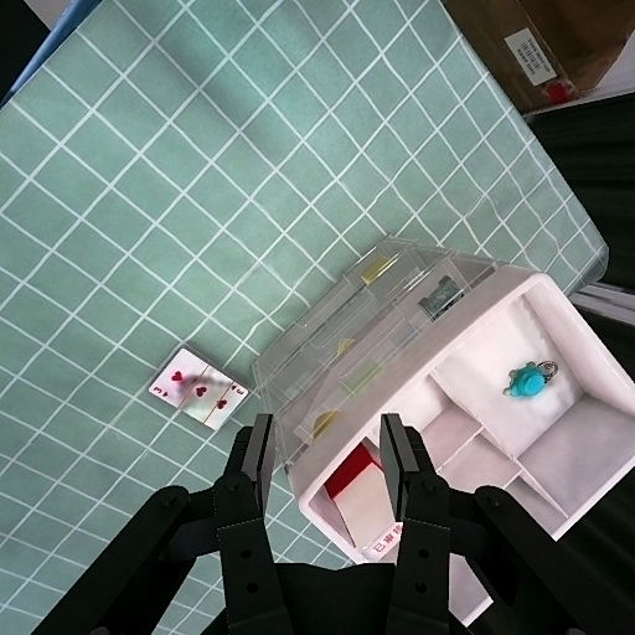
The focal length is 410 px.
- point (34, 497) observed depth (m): 0.414
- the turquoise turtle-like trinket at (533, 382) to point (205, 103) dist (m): 0.352
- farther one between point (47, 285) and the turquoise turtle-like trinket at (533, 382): point (47, 285)
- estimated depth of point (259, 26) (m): 0.354
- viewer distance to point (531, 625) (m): 0.103
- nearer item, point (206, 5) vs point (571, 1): point (206, 5)
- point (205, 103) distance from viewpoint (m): 0.358
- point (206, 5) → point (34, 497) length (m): 0.489
